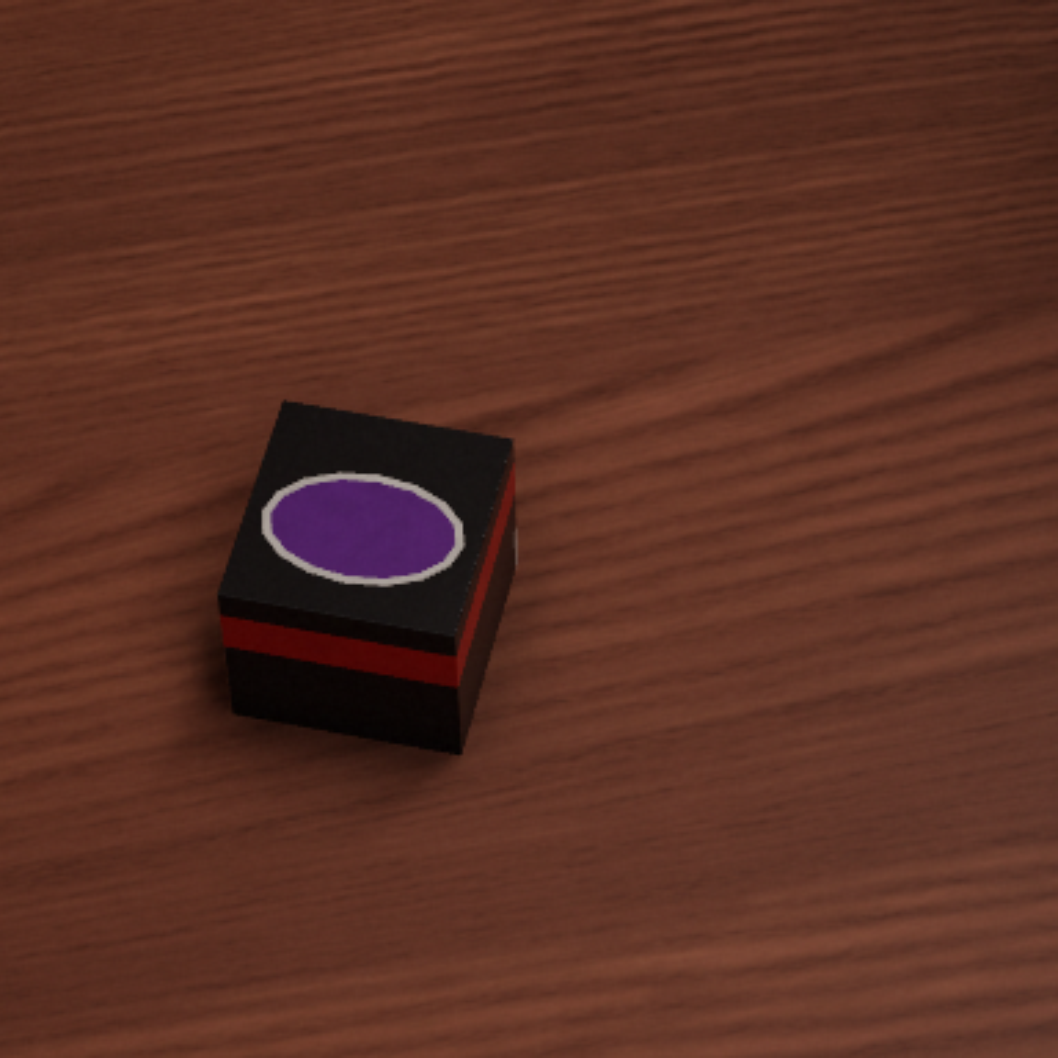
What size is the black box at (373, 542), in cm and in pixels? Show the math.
Physical size ≈ 5.6 cm
Edge pixels: (339, 732), (396, 419)
Apparent size = √((396 − 339)² + (732 − 419)²) = 318 px
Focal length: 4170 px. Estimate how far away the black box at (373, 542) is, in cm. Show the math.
Depth = focal length × physical size ÷ apparent size = 4170 × 5.6 ÷ 318 = 73.4 cm
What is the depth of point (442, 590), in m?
0.71
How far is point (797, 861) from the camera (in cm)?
71.9
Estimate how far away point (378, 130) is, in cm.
82.7
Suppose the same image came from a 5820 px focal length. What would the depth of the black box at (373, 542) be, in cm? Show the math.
Depth = focal length × physical size ÷ apparent size = 5820 × 5.6 ÷ 318 = 102.5 cm
